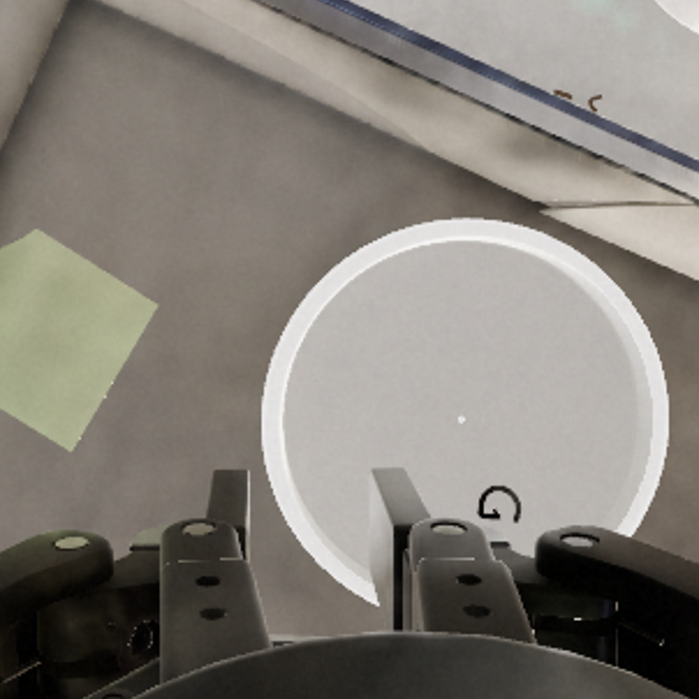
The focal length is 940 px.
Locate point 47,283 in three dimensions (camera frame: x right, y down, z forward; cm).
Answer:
(-8.6, -1.9, 26.2)

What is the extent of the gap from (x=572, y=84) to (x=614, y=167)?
11.2 cm

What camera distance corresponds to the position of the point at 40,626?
0.137 m

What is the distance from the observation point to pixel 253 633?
0.340 feet

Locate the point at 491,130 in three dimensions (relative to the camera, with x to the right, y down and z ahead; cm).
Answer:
(2.9, -4.6, 19.7)

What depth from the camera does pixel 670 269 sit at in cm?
28.4

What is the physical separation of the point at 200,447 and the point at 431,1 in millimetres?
150

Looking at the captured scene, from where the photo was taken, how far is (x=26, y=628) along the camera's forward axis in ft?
0.462

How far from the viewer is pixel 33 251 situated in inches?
10.22

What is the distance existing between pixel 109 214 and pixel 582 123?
14.7cm

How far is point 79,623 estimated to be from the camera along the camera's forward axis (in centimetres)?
13.5

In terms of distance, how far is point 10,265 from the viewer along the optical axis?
0.260 meters

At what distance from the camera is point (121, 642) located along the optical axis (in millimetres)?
138

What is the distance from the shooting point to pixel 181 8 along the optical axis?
0.690ft

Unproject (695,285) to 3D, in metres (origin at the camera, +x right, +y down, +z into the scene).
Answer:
(0.100, -0.020, 0.286)
